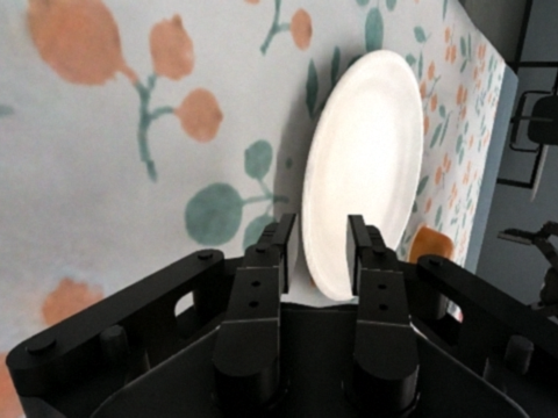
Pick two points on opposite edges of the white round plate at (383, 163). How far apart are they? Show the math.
Physical size ≈ 19.3 cm
Edges: (337, 300), (387, 50)
Apparent size = √((387 - 337)² + (300 - 50)²) = 255 px
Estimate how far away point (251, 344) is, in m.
0.07
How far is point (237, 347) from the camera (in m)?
0.06
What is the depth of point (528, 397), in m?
0.07
